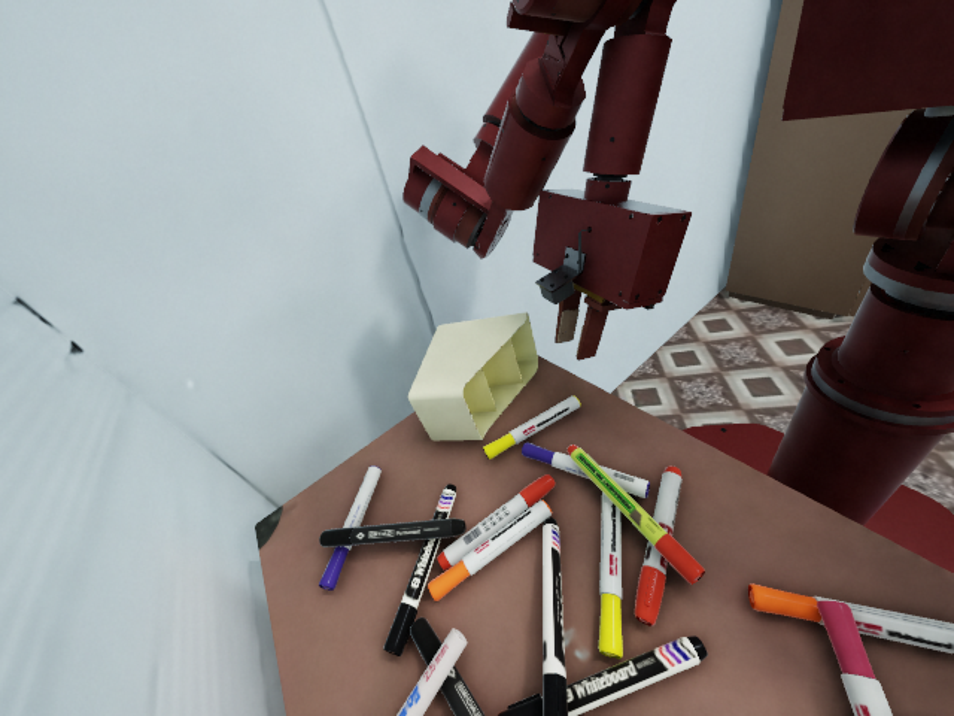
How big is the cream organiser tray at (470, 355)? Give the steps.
Actual size ≈ 16.2 cm
Edges: (464, 321), (482, 439)
Size in pixels = √((482 - 464)² + (439 - 321)²) = 119 px
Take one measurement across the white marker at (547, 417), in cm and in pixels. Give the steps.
Actual size ≈ 9.2 cm
Edges: (512, 438), (578, 400)
Size in pixels = √((578 - 512)² + (438 - 400)²) = 76 px
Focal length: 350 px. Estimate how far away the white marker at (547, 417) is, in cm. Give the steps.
Distance = focal length × actual size / size in pixels = 350 × 9.2 / 76 = 42.4 cm
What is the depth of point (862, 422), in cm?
40.6
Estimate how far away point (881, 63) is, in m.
0.251
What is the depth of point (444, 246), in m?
0.722
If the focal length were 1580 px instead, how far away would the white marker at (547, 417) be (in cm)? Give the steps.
Distance = focal length × actual size / size in pixels = 1580 × 9.2 / 76 = 191.3 cm
